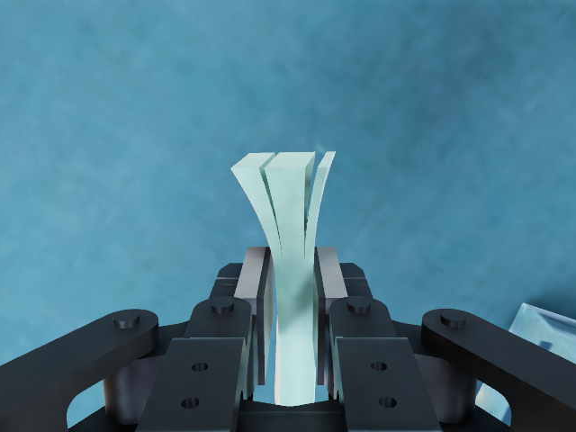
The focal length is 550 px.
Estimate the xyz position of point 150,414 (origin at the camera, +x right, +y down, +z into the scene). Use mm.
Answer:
(-18, 26, 74)

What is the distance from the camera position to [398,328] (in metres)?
0.117

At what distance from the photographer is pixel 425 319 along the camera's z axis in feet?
0.360

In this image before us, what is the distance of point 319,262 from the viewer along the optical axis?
142 millimetres

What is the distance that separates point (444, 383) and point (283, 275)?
0.051 metres

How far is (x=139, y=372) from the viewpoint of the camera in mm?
106

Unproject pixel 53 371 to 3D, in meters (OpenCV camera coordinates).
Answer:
(-0.039, 0.026, 0.093)

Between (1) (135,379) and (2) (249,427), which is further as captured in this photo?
(1) (135,379)

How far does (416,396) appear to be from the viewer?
7.7 centimetres

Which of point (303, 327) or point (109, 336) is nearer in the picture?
point (109, 336)

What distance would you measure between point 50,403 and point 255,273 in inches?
2.25

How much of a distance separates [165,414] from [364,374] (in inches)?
1.14

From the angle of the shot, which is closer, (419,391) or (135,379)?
(419,391)

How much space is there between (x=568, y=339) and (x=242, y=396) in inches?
8.99

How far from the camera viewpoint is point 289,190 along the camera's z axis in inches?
5.33

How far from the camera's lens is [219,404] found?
75mm

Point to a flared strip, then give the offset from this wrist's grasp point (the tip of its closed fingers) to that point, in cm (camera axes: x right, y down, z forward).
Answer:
(289, 197), offset (-0.1, -2.5, -1.8)

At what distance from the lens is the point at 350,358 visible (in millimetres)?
86
